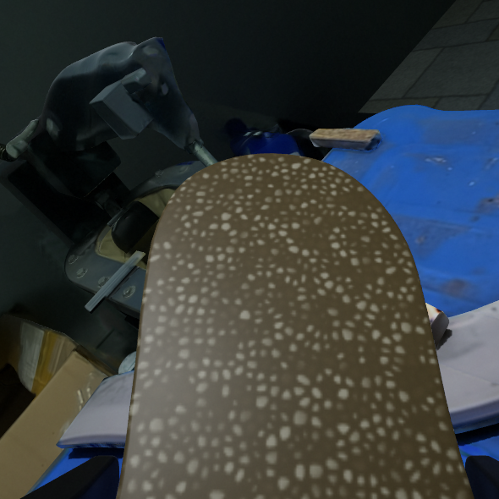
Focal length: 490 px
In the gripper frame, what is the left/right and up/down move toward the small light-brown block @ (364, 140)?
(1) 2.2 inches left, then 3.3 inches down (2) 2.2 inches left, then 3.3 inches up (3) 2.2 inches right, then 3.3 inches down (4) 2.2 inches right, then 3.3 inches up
4
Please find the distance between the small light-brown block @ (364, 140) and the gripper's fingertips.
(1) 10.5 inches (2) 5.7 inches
1
